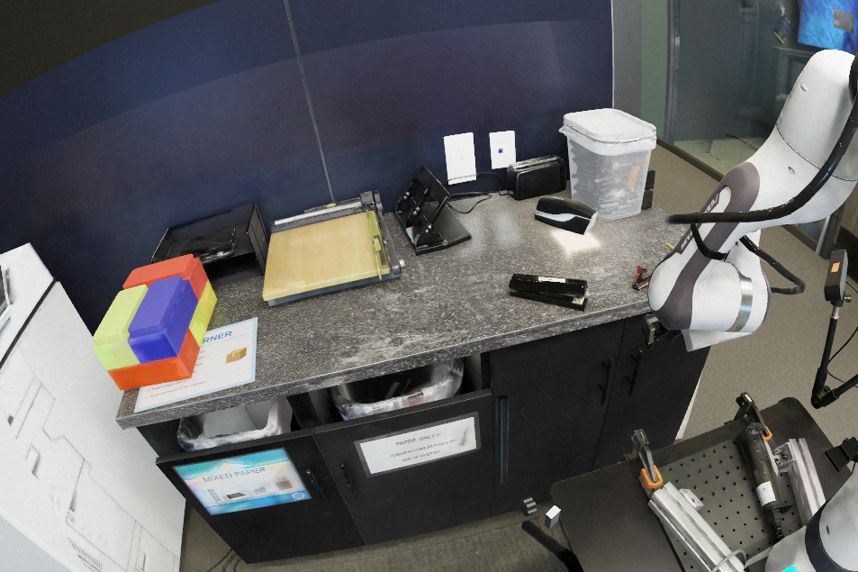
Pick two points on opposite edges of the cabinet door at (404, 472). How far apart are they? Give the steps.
Physical size ~ 39.8 cm
Edges: (339, 487), (492, 453)
Size in the image = sqrt((492 - 339)**2 + (487 - 453)**2) = 157 px
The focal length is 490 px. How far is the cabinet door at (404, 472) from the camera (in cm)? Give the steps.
Depth = focal length * physical size / size in the image = 490 * 39.8 / 157 = 124.2 cm
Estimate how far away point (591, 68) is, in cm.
118.0
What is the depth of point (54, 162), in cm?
108.5
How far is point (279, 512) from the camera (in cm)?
123.1
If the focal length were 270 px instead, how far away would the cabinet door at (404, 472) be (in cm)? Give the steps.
Depth = focal length * physical size / size in the image = 270 * 39.8 / 157 = 68.4 cm
